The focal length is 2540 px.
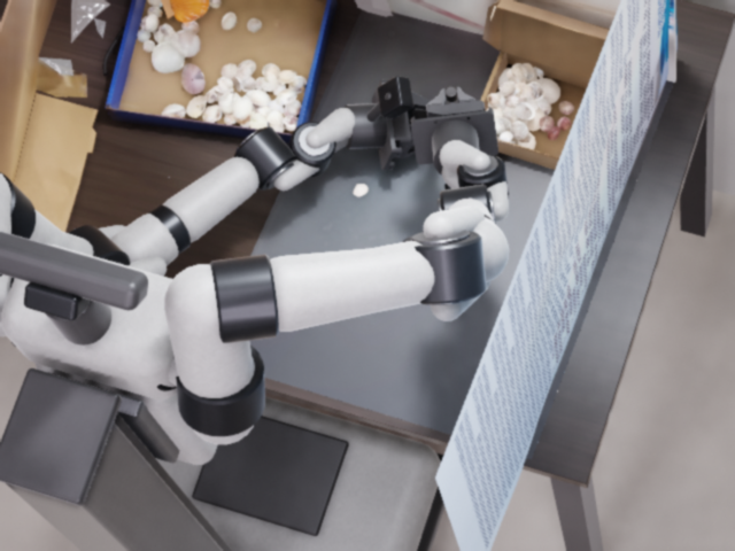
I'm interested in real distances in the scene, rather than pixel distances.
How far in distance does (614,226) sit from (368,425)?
0.856 meters

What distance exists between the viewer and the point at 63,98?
3.398 metres

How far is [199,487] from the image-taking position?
12.351 ft

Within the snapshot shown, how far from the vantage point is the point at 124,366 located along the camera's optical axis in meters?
2.724

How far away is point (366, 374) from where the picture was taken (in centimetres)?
322.6

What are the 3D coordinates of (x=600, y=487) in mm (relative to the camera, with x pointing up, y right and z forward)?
(-326, 358, 3909)

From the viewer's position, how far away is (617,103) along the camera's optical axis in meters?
2.918

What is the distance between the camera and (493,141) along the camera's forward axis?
312.2 cm

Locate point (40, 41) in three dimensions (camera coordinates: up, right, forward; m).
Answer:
(0.313, -0.437, 3.395)

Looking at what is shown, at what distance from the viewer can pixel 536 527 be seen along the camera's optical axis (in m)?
3.902

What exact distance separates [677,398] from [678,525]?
0.200 meters

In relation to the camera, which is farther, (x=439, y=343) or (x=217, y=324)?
(x=439, y=343)

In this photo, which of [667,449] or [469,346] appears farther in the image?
[667,449]

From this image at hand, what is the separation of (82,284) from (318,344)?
0.693m

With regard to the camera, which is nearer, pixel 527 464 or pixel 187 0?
pixel 527 464

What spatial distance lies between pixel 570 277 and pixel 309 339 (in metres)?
0.395

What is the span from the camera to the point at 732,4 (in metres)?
3.344
